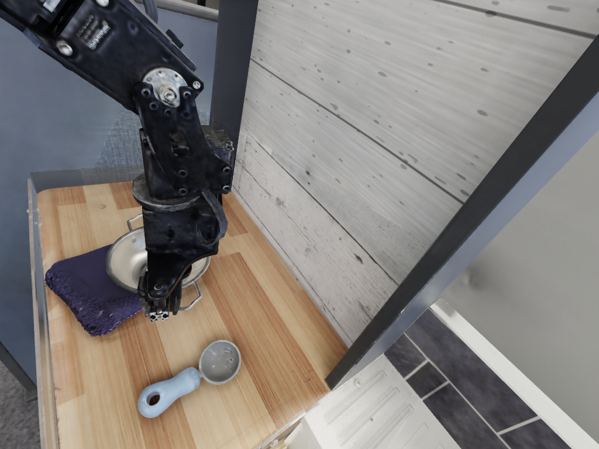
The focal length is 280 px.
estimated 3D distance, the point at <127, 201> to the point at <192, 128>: 0.324 m
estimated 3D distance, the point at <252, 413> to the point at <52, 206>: 0.349 m
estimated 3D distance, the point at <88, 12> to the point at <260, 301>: 0.286 m
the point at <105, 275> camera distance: 0.289 m
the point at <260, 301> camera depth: 0.329 m
